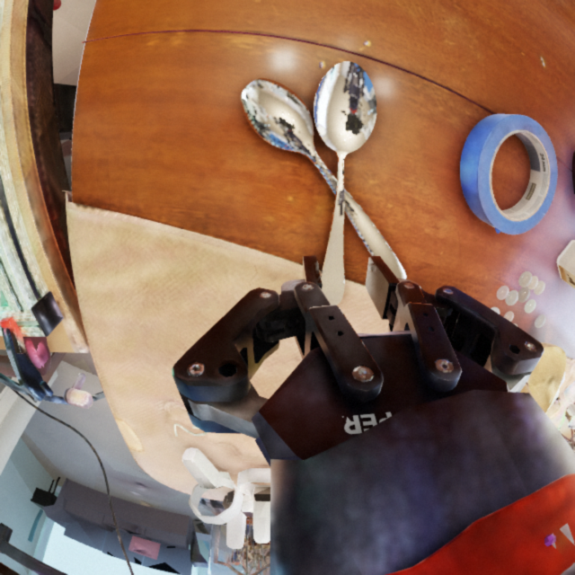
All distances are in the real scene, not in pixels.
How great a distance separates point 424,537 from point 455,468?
11 millimetres

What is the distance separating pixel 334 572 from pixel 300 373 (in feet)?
0.193

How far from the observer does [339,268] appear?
234mm

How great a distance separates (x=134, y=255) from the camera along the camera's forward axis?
22.9cm

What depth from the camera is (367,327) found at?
27.2cm

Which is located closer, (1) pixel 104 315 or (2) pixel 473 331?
(2) pixel 473 331

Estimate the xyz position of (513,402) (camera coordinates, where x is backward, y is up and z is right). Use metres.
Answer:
(-0.038, -0.021, 0.042)

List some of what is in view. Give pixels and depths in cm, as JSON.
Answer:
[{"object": "blue masking tape", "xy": [478, 171], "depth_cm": 17.2}, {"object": "silver spoon", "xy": [280, 105], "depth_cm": 16.5}, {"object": "controller", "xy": [198, 470], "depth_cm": 36.0}]

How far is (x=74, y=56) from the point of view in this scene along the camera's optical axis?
624 mm

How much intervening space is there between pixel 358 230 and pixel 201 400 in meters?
0.181

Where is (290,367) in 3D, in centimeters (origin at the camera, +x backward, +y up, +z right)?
(-29.7, -8.6, 0.3)

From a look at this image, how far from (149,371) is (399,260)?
0.294 meters

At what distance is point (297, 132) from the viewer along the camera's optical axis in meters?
0.174

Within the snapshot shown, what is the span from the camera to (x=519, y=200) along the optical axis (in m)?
0.206

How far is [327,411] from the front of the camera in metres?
0.069

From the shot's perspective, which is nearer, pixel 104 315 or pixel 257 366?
pixel 257 366

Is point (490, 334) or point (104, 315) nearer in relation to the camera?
point (490, 334)

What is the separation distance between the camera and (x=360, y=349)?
0.080 metres
